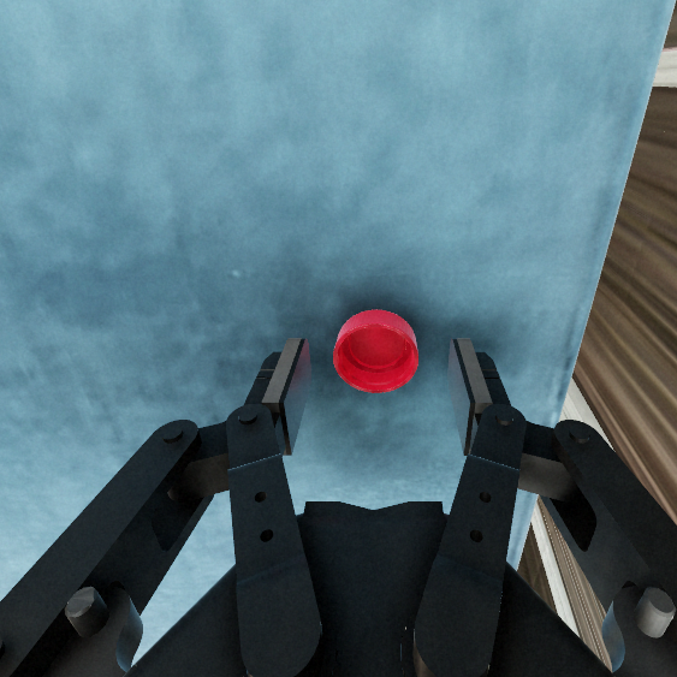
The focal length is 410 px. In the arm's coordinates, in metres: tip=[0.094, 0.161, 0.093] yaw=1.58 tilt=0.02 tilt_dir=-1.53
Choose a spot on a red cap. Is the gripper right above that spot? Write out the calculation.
Red cap: at (390, 345)
Where the gripper would land: (380, 344)
Offset right in the image ≈ 0.004 m
Offset up in the image ≈ 0.000 m
Image right, in the arm's axes = (cos(yaw), sin(yaw)) = (cos(1.58), sin(1.58)) = (-0.009, 1.000)
Image up, in the arm's axes = (-sin(yaw), cos(yaw)) = (-1.000, -0.009)
Move = offset right × image right + offset up × image up = 0.004 × (-0.009, 1.000) + 0.000 × (-1.000, -0.009) = (0.000, 0.004) m
New position = tip + move = (0.094, 0.161) + (0.000, 0.004) = (0.094, 0.165) m
Distance to move = √(0.000² + 0.004²) = 0.004 m
Lined up (within 0.02 m)? 0.004 < 0.02, so yes
